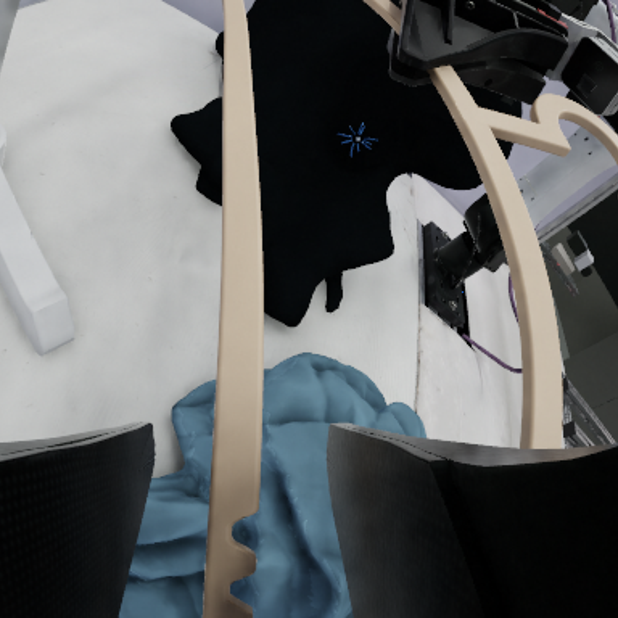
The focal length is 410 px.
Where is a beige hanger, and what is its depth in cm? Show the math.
Location: (237, 263)
Opposite edges: (218, 308), (263, 310)
Apparent size = sqrt((263 - 218)**2 + (310 - 308)**2) = 45 px
Actual size ~ 1.1 cm
Depth = focal length * actual size / apparent size = 410 * 1.1 / 45 = 10.0 cm
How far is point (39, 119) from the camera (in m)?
0.341
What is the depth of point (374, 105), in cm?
42.1
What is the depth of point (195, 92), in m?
0.501
